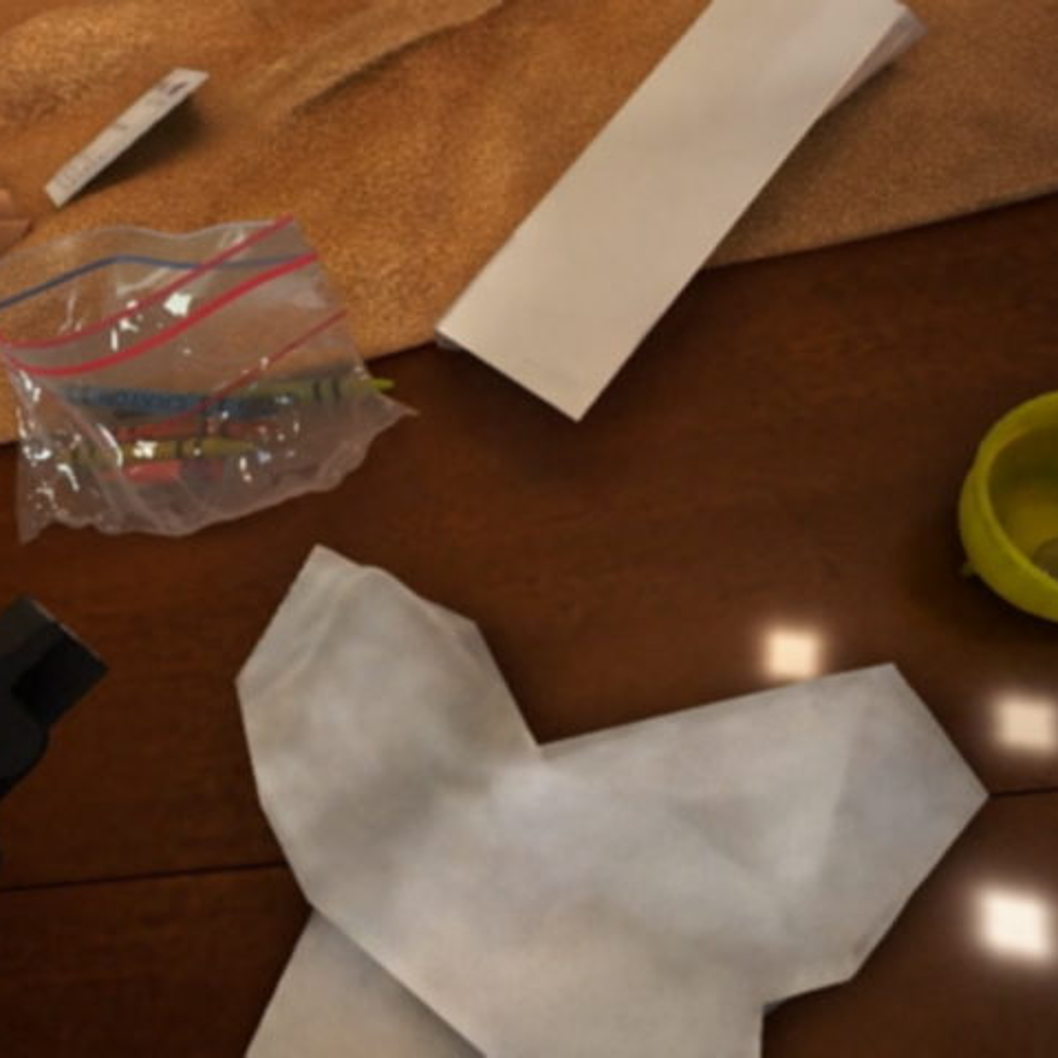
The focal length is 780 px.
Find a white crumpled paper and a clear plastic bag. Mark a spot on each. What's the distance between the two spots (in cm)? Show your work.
White crumpled paper: at (660, 951), depth: about 18.5 cm
Clear plastic bag: at (188, 329), depth: about 21.4 cm
Gap in the image plane: about 19.7 cm
Depth gap = 21.4 - 18.5 = 2.9 cm
Straight-line distance = sqrt(gap in the image plane^2 + depth gap^2) = sqrt(19.7^2 + 2.9^2) = 19.9 cm
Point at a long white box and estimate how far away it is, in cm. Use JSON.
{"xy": [770, 56], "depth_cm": 24.2}
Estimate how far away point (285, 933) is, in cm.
21.4
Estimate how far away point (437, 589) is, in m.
0.245
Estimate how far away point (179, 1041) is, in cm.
20.8
